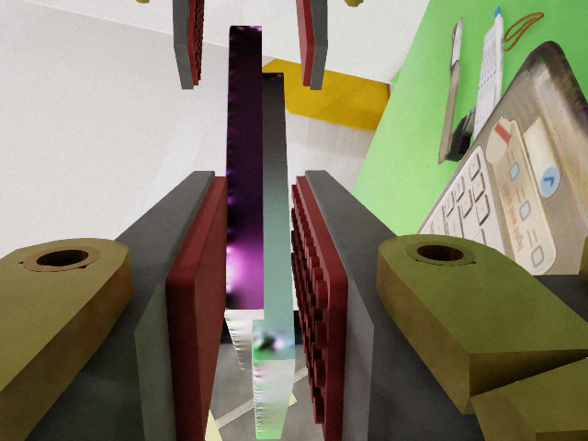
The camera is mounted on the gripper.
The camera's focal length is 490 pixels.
Q1. What distance is the brown rubber band located at 533,21 from the camera at?
A1. approximately 0.271 m

Q2. Please determine whether the point at 493,203 is closer to the camera than the white flat ribbon cable located at 483,101.
A2. yes

Q3. What depth does the camera see the point at 243,169 at?
A3. approximately 0.102 m

Q4. Estimate, in the real 3D scene, the distance from the point at 493,203 to the white flat ribbon cable located at 483,101.
A4. approximately 0.116 m

